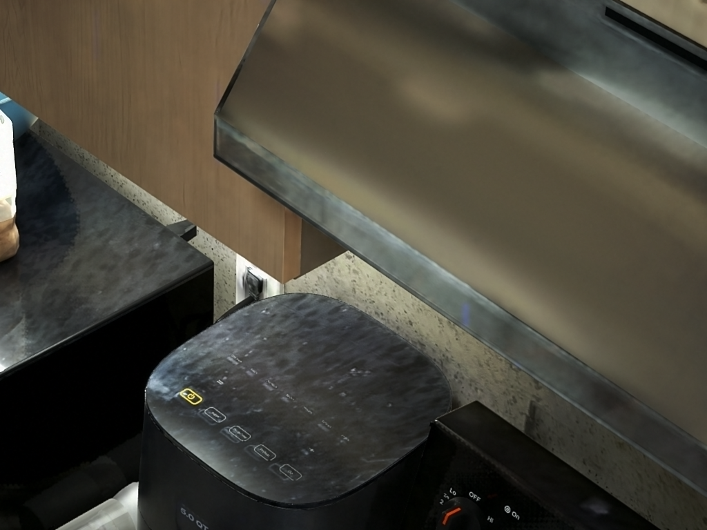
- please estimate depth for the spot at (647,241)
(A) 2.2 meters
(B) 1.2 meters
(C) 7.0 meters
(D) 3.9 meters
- B
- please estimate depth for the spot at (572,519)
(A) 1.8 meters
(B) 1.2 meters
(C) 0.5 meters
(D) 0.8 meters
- A
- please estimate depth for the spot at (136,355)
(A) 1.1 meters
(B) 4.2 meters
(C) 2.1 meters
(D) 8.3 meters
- C
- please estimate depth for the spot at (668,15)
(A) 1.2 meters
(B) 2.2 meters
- A
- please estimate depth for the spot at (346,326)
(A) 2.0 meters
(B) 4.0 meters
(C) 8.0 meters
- A
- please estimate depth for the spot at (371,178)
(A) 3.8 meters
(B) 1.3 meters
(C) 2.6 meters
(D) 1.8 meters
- B
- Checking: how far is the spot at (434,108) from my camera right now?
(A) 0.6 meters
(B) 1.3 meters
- B
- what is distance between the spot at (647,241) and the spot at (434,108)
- 0.2 meters
